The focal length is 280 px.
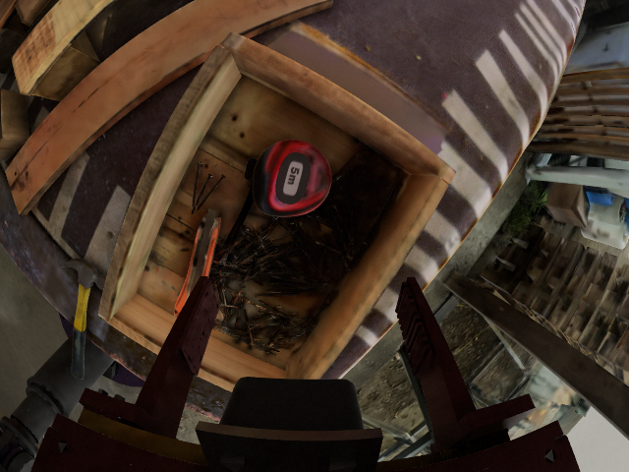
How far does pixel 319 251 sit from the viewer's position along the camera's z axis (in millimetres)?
301

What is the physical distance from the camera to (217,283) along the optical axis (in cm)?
29.7

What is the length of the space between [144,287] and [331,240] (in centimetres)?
23.7

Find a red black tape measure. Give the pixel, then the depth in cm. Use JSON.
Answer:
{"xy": [289, 188], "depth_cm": 24.5}

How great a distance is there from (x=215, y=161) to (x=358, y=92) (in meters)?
0.186

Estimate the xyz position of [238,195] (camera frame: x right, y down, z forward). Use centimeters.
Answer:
(-8.1, -4.3, 28.5)

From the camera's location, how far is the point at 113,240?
0.308m

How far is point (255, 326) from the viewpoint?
1.025 feet

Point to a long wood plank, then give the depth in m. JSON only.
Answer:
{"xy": [122, 84], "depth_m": 0.247}

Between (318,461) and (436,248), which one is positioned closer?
(318,461)

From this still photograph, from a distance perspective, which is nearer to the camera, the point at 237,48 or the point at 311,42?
the point at 237,48

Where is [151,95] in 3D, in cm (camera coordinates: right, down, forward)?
(-20.3, -17.5, 27.5)

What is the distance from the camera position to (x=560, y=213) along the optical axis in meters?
1.228

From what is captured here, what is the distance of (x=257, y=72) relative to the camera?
0.229 m

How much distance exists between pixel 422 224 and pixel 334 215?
0.308ft

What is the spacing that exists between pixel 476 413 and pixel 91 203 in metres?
0.434

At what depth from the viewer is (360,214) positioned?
0.296 meters

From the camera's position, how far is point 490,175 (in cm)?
34.5

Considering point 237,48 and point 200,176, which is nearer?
point 237,48
